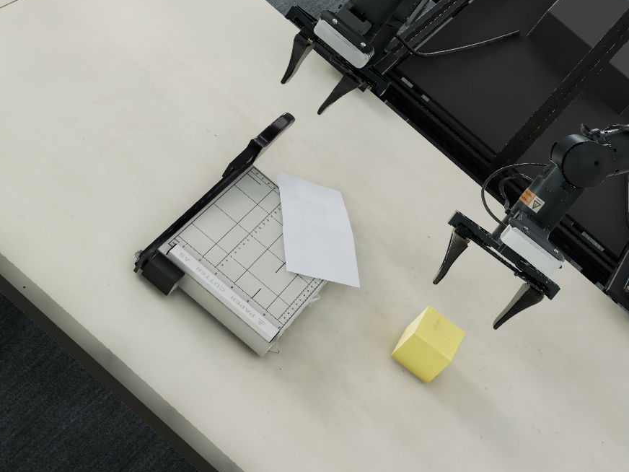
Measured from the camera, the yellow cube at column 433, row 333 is 1.38 m away.
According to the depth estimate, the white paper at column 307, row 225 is 1.42 m from the camera.
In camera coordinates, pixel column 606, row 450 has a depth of 1.49 m.
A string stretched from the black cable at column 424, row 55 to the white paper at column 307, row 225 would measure 0.54 m.
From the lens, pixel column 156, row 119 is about 1.47 m away.
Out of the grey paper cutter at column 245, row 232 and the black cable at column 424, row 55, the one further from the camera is the black cable.
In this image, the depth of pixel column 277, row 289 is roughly 1.34 m.
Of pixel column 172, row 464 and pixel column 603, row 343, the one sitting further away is pixel column 172, row 464.
